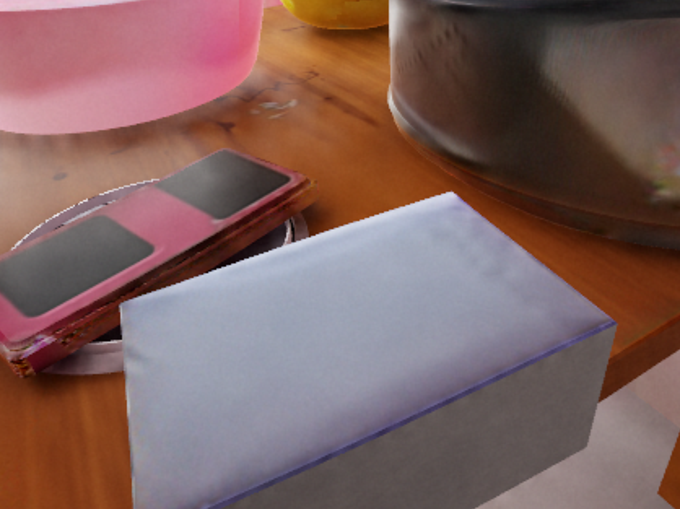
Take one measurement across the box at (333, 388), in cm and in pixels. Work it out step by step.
Actual span ≈ 12.9 cm
Opposite edges: (131, 490), (559, 276)
Apparent span = √((559 - 131)² + (490 - 276)²) = 479 px
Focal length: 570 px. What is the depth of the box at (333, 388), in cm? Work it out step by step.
Distance = focal length × actual span / apparent span = 570 × 12.9 / 479 = 15.4 cm
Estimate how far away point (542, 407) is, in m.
0.162
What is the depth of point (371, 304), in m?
0.172
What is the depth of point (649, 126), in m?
0.244
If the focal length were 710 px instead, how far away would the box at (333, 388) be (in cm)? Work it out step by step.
Distance = focal length × actual span / apparent span = 710 × 12.9 / 479 = 19.1 cm
